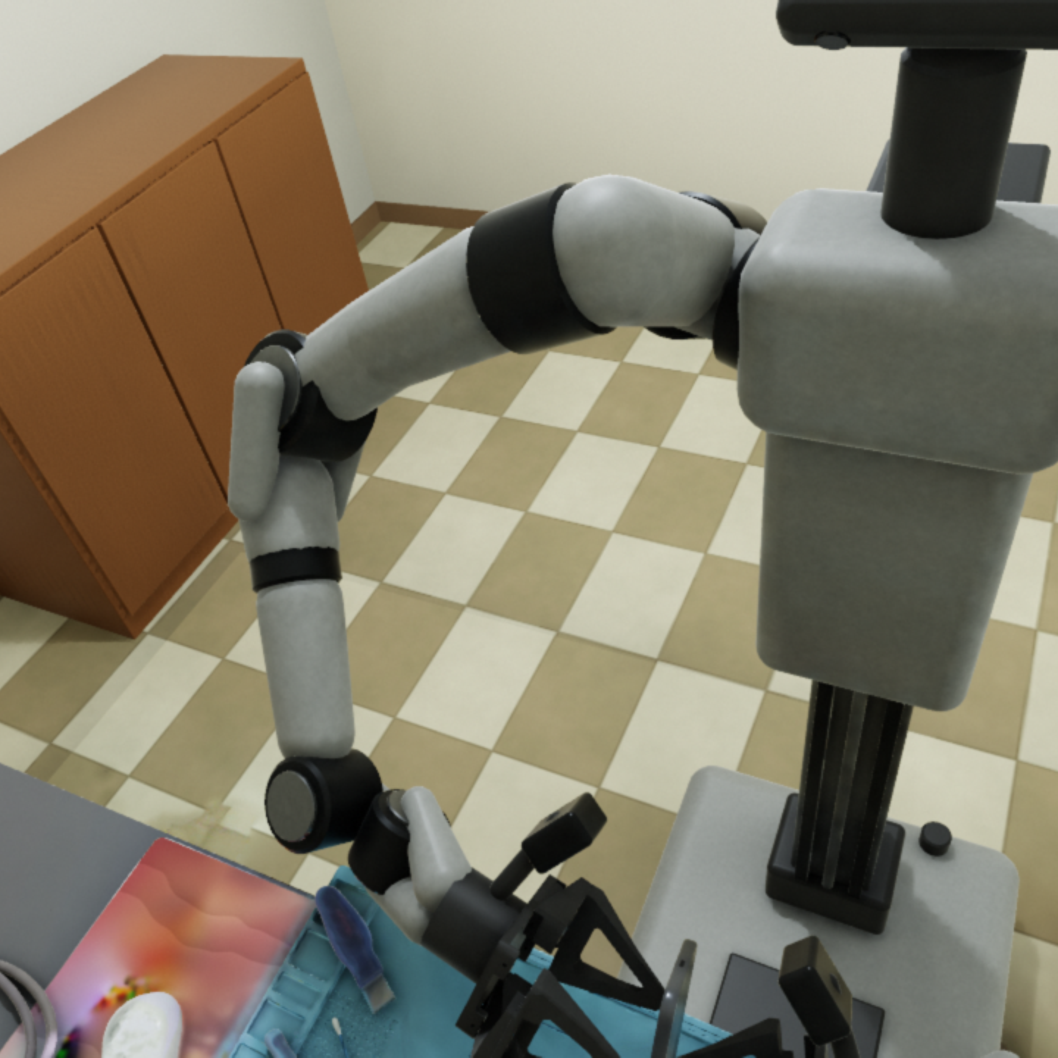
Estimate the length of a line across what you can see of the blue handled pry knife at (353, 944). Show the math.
Physical size ≈ 11.4 cm
Edge pixels: (324, 886), (384, 1006)
Size in pixels = √((384 - 324)² + (1006 - 886)²) = 134 px
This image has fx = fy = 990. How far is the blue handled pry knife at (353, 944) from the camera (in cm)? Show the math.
Depth = focal length · physical size / size in pixels = 990 · 11.4 / 134 = 84.2 cm
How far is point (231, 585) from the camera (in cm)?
224.4
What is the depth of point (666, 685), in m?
1.886
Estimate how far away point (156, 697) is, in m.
2.041
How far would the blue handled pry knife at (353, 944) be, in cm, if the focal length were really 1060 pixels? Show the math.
Depth = focal length · physical size / size in pixels = 1060 · 11.4 / 134 = 90.2 cm
